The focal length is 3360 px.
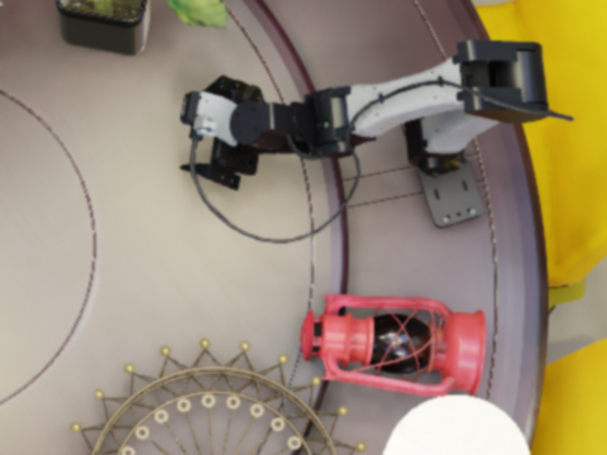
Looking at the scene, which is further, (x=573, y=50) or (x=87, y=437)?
(x=573, y=50)

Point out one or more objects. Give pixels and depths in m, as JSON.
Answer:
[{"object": "red lantern", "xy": [410, 353], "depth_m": 4.431}]

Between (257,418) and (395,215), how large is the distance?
0.347 m

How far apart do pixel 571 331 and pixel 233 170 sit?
3.487ft

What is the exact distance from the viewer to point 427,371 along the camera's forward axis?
14.637ft

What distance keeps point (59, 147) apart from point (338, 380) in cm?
49.8

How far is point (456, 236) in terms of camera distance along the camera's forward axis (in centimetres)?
457.5

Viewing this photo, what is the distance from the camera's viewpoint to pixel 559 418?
15.411 ft

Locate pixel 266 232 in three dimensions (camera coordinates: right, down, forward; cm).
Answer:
(-4.9, 0.6, 451.8)

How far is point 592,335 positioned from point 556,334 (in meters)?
0.057

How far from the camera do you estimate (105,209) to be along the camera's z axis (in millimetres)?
4516

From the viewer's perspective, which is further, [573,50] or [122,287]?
[573,50]

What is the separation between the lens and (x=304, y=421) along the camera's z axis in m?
4.466

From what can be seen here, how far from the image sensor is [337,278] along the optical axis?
4.509 meters

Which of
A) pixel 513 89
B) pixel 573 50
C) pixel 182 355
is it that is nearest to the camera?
pixel 513 89

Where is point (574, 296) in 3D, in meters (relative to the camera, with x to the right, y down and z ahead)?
(0.406, 0.103, 5.036)

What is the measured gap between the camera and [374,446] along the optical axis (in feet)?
14.797

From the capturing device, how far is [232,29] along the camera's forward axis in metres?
4.576
